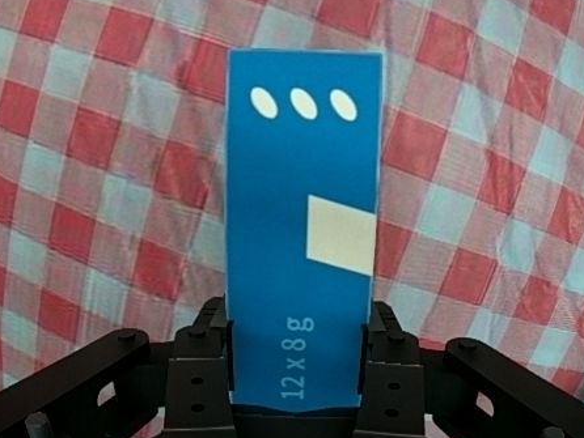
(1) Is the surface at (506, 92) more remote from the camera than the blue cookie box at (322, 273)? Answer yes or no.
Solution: Yes
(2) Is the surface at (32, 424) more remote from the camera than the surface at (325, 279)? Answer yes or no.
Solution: No
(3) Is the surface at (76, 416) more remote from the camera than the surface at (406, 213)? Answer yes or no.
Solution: No
